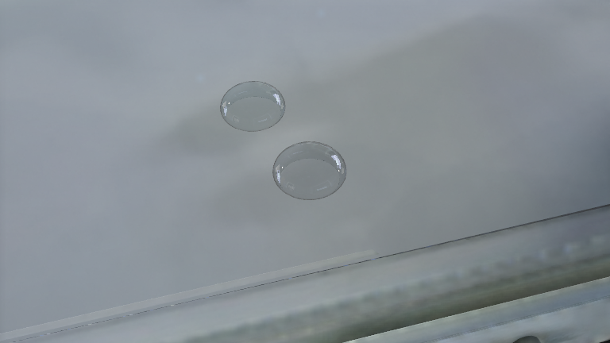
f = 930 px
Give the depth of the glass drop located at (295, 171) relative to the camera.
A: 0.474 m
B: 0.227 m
B
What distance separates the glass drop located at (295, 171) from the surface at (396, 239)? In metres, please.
0.030 m
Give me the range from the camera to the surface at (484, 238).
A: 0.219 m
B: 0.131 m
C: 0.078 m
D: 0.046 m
A
